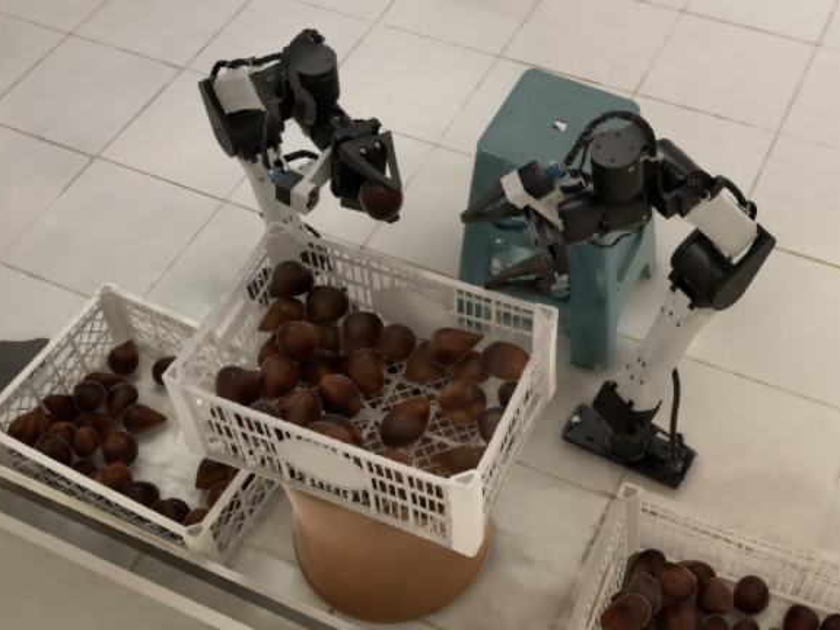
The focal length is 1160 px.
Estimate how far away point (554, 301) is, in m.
1.841
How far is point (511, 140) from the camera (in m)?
1.711
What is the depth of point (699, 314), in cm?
157.0
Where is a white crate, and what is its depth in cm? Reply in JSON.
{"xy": [455, 498], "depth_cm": 126.0}
